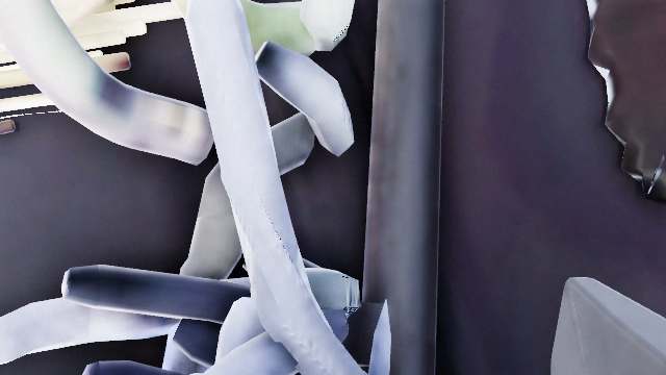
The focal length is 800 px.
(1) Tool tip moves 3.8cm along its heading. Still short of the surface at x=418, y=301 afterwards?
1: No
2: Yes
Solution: 1: No
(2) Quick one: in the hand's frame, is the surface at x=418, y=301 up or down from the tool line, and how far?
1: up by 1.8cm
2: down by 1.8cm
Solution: 2: down by 1.8cm
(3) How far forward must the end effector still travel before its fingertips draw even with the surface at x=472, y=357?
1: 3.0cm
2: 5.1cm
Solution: 1: 3.0cm
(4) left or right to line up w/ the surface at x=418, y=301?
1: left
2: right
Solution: 2: right
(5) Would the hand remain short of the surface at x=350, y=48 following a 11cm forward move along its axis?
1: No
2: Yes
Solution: 1: No
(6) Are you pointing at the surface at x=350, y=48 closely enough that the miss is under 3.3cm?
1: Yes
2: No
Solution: 1: Yes
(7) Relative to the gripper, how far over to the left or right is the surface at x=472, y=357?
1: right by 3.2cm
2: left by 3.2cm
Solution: 1: right by 3.2cm
